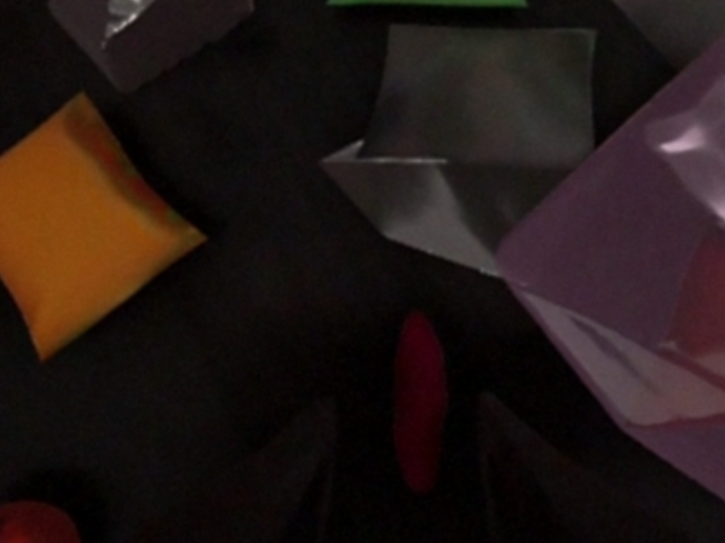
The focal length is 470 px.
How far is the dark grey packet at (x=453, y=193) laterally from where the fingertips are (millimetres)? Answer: right 15 mm
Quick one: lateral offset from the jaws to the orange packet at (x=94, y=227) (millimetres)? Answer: left 89 mm
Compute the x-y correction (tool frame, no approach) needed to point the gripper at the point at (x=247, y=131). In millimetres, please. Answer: left 57 mm and up 63 mm
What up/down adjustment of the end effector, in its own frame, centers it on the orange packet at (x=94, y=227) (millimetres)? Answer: up 42 mm
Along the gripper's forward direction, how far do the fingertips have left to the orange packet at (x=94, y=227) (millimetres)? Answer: 27 mm
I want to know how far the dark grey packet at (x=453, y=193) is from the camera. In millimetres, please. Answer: 152 mm
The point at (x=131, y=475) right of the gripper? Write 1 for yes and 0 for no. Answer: 0
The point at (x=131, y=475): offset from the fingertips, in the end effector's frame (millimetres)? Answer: left 81 mm, down 28 mm and forward 5 mm
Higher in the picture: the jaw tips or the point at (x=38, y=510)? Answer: the jaw tips
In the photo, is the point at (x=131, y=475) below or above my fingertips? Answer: below
